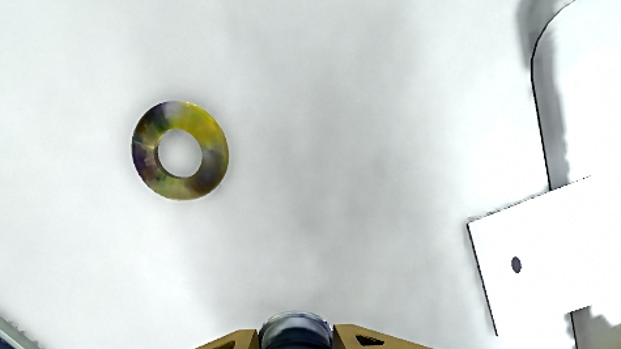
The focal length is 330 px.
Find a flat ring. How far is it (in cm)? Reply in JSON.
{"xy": [211, 171], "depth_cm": 12.3}
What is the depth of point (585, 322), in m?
0.149
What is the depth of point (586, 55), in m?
0.111
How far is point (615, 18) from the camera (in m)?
0.108
